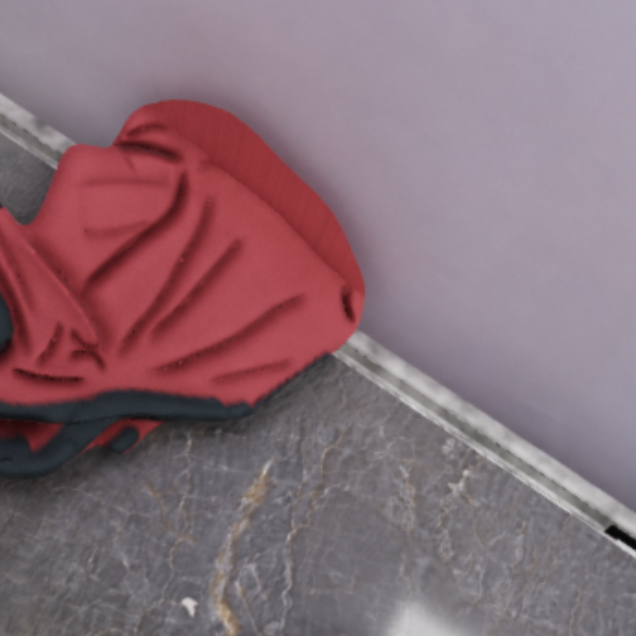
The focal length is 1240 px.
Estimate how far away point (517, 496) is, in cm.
75.6
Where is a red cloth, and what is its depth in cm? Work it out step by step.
Location: (117, 295)
Endpoints: (61, 156), (147, 433)
Apparent span = sqrt((147 - 61)^2 + (433 - 156)^2) = 290 px
Actual span: about 18.5 cm
Distance = focal length * actual span / apparent span = 1240 * 18.5 / 290 = 79.1 cm
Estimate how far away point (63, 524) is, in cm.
70.1
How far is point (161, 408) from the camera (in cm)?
72.6
